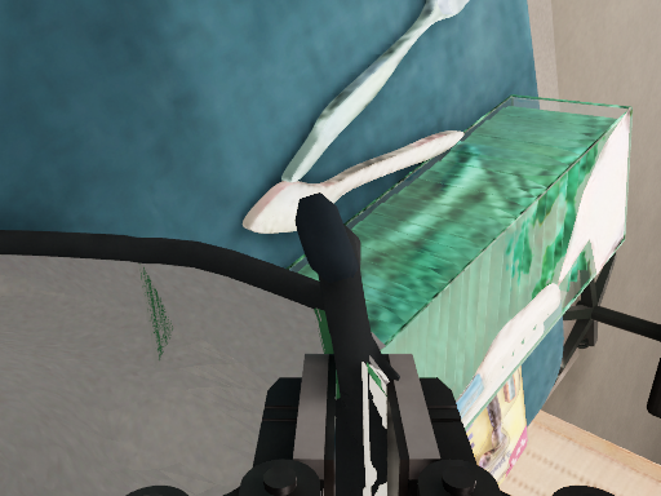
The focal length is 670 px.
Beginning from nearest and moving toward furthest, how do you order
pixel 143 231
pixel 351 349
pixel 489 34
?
pixel 351 349
pixel 143 231
pixel 489 34

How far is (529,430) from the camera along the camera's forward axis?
1.193m

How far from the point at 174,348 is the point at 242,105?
0.127 m

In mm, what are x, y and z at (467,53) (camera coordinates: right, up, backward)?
(87, 122, -422)

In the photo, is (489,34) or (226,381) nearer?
(226,381)

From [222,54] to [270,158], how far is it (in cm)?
5.6

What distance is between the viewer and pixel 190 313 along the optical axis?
0.232 metres

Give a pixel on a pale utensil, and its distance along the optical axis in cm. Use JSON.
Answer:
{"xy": [345, 101], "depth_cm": 34.1}

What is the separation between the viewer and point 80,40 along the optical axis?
0.247m

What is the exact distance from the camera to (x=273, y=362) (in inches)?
8.97

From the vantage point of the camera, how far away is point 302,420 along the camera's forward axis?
0.117 meters

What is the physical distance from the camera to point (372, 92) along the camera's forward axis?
353mm

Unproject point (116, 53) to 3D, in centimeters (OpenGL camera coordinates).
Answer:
(-8.2, 7.5, -25.8)

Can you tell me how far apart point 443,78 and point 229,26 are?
0.539ft

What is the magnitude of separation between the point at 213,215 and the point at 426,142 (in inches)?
5.92

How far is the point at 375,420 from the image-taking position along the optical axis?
0.126 metres

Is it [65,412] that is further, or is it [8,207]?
[8,207]

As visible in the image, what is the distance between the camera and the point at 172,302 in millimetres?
232

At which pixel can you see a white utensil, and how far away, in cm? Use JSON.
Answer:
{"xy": [283, 211], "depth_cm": 32.8}
